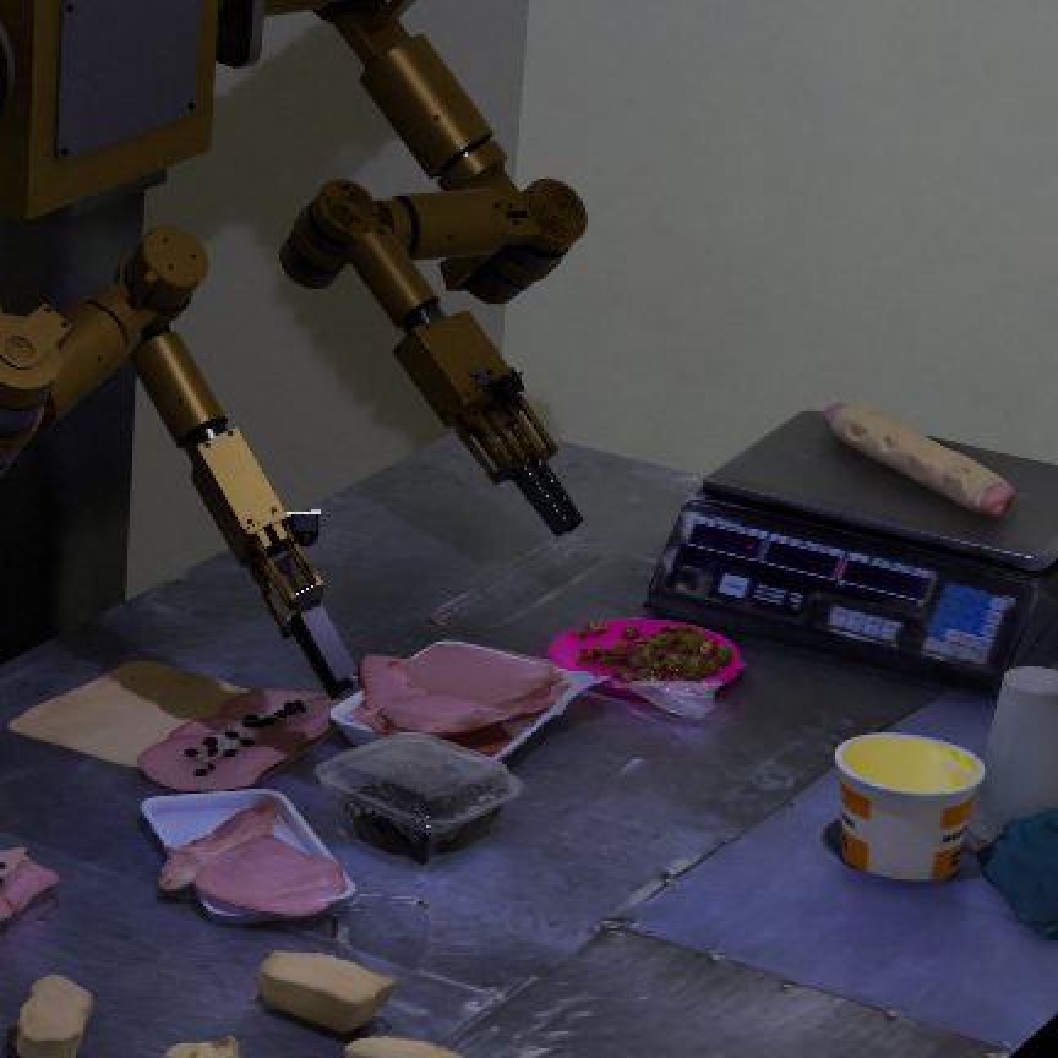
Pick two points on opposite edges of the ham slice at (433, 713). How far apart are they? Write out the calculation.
Real span ~ 12.4 cm
Edge pixels: (377, 713), (518, 713)
Apparent span = 518 - 377 = 141 px
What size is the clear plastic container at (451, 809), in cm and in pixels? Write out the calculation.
Real span ~ 15.4 cm
Edge pixels: (326, 761), (496, 829)
Apparent span = sqrt((496 - 326)**2 + (829 - 761)**2) = 183 px
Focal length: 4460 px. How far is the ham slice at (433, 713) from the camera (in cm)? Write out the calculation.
Distance = focal length * real span / apparent span = 4460 * 12.4 / 141 = 392.2 cm
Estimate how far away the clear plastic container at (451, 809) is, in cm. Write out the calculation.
Distance = focal length * real span / apparent span = 4460 * 15.4 / 183 = 375.3 cm
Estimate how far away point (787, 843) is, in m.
3.78
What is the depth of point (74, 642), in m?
4.12
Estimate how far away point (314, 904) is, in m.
3.60
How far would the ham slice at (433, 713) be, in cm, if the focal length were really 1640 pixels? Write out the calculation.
Distance = focal length * real span / apparent span = 1640 * 12.4 / 141 = 144.2 cm
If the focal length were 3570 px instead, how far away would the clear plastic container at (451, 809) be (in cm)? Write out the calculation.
Distance = focal length * real span / apparent span = 3570 * 15.4 / 183 = 300.4 cm
